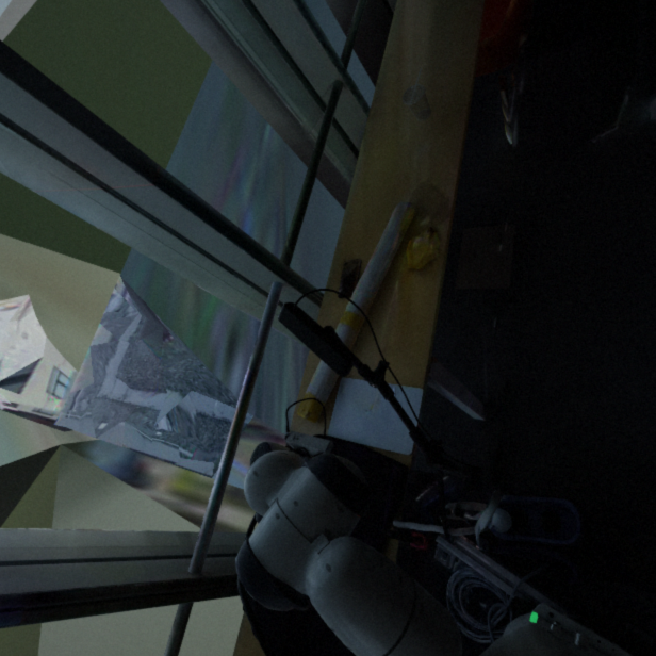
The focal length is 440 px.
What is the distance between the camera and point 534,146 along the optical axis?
2239 millimetres

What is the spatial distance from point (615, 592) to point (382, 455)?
0.608 m

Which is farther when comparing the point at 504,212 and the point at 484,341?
the point at 504,212

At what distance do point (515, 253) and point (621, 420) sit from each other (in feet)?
2.762

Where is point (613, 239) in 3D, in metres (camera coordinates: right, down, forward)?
(1.229, -0.384, 1.872)

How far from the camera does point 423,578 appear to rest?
1050 millimetres

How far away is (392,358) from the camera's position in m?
1.438

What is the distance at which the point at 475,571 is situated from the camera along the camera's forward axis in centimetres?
98.8

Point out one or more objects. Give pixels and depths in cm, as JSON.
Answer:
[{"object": "coiled grey cable", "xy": [489, 586], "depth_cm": 96.2}, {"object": "crumpled yellow tape", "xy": [422, 253], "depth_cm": 149.8}, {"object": "white tube", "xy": [390, 246], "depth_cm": 153.7}]

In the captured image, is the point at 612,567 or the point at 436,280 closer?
the point at 612,567

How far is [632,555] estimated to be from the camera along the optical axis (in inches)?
34.62

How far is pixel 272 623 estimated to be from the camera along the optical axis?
4.197 ft

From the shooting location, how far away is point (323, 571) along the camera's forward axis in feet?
1.784

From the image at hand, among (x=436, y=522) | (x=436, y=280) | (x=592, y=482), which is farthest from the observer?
(x=592, y=482)

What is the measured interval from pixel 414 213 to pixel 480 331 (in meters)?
0.729

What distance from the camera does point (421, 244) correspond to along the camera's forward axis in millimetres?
1511

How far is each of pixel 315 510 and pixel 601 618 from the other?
668 mm

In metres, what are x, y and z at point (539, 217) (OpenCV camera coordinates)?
(1.015, -0.531, 2.085)
